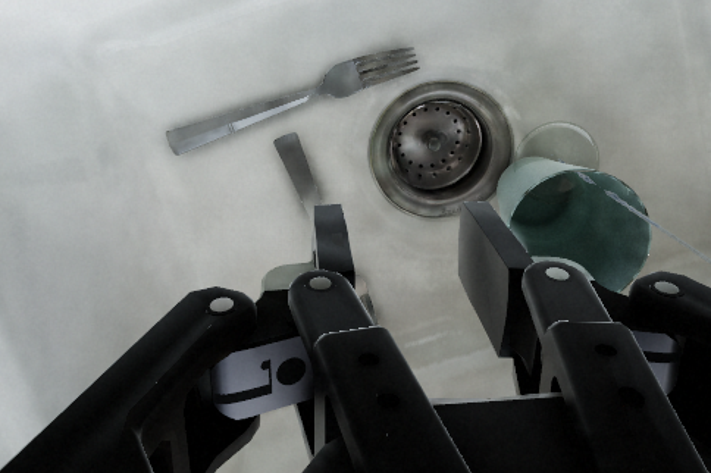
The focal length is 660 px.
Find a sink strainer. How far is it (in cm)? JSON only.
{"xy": [442, 130], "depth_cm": 56.5}
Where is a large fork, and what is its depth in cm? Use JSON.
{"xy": [193, 137], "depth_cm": 51.6}
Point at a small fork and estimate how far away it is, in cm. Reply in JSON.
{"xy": [300, 175], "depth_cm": 52.4}
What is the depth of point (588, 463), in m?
0.083
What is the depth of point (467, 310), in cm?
55.5
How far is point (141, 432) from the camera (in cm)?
8.9
